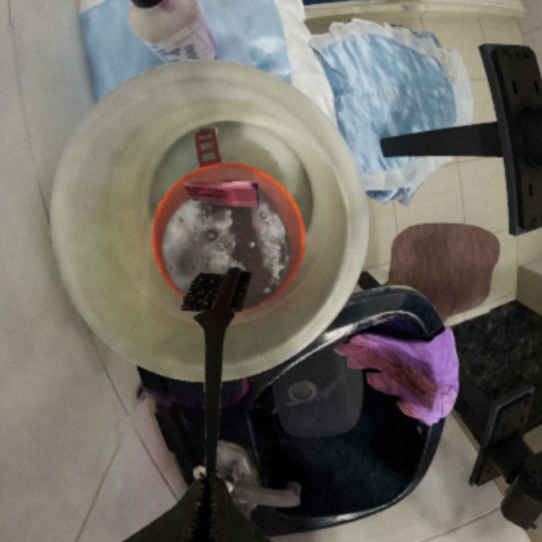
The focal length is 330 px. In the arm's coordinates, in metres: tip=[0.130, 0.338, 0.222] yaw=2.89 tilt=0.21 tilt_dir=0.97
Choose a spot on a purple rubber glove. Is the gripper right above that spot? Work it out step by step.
Purple rubber glove: pixel (421, 374)
Where the gripper would land: (233, 307)
Gap right in the image ≈ 0.252 m
Gap up in the image ≈ -0.125 m
Image right, in the arm's axes = (cos(yaw), sin(yaw)) = (cos(2.89), sin(2.89)) = (-0.969, 0.249)
Image up, in the arm's axes = (-sin(yaw), cos(yaw)) = (-0.249, -0.969)
Move = gap right × image right + gap up × image up = 0.252 × (-0.969, 0.249) + (-0.125) × (-0.249, -0.969) = (-0.213, 0.184) m
New position = tip + move = (0.130, 0.338) + (-0.213, 0.184) = (-0.083, 0.522) m
Length of the move = √((-0.213)² + 0.184²) = 0.281 m
Lined up (within 0.02 m)? 0.281 ≥ 0.02, so no
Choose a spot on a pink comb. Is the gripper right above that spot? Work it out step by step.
Pink comb: pixel (246, 189)
Where the gripper would land: (233, 307)
Gap right in the image ≈ 0.010 m
Gap up in the image ≈ 0.113 m
Image right, in the arm's axes = (cos(yaw), sin(yaw)) = (cos(2.89), sin(2.89)) = (-0.969, 0.249)
Image up, in the arm's axes = (-sin(yaw), cos(yaw)) = (-0.249, -0.969)
Move = gap right × image right + gap up × image up = 0.010 × (-0.969, 0.249) + 0.113 × (-0.249, -0.969) = (-0.038, -0.107) m
New position = tip + move = (0.130, 0.338) + (-0.038, -0.107) = (0.092, 0.231) m
Length of the move = √((-0.038)² + (-0.107)²) = 0.114 m
Lined up (within 0.02 m)? 0.114 ≥ 0.02, so no
